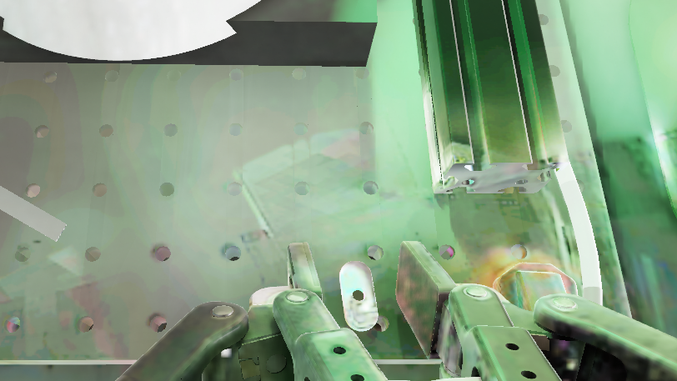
Hey, how wide's the small oblong metal plate @ (354, 272)? Measure in m. Format: JSON
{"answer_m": 0.01}

